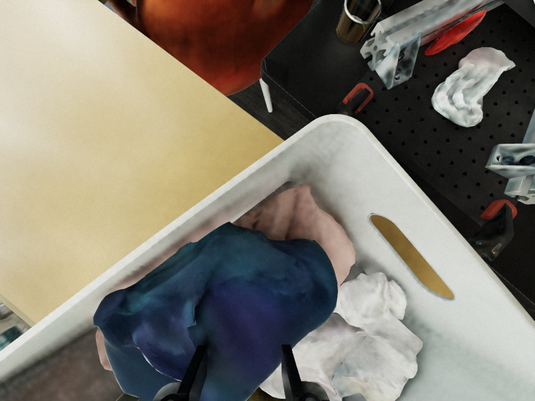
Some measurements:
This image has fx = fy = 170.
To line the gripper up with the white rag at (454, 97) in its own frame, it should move 0.300 m right and 0.281 m up.
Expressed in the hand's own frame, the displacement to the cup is 0.147 m right, 0.399 m up and 0.096 m forward.
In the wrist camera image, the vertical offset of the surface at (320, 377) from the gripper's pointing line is 0.080 m down.
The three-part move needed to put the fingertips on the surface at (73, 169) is 0.279 m left, 0.182 m up and 0.130 m forward.
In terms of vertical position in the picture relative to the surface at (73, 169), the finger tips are further down.
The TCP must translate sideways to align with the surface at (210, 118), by 0.065 m left.
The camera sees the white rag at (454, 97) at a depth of 0.251 m.
